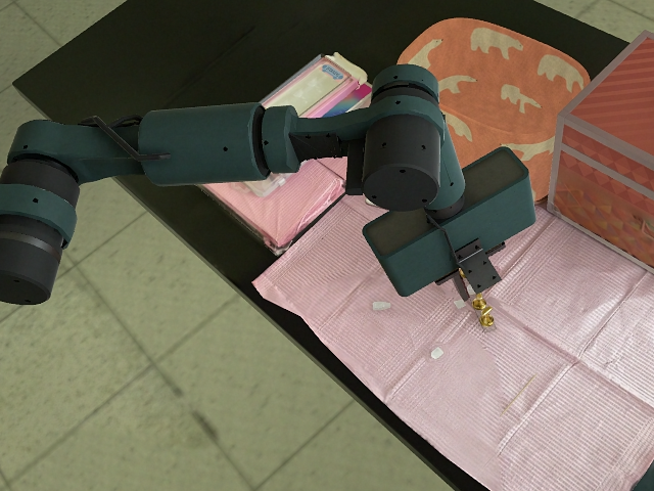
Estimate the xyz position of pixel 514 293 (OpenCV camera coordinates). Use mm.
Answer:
(206, 52, 804)

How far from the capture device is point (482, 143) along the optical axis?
0.81 meters

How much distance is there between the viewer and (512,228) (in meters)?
0.69

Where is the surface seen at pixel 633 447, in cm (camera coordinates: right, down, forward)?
(29.0, 19.1, 69.3)

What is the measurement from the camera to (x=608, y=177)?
732 millimetres

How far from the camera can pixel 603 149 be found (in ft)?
2.33

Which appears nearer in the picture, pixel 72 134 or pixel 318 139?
pixel 318 139

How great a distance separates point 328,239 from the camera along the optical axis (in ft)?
2.92

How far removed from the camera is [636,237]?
766mm

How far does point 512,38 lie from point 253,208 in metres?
0.37

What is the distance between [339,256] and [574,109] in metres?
0.31

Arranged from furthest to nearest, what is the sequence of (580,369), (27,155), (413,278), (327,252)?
(327,252), (580,369), (413,278), (27,155)

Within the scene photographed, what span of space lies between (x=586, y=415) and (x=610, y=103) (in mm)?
307

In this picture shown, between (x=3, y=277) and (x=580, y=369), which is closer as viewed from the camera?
(x=3, y=277)

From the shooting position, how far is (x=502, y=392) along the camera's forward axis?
0.75 meters

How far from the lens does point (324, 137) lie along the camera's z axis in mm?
533

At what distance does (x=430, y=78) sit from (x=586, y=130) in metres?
0.24
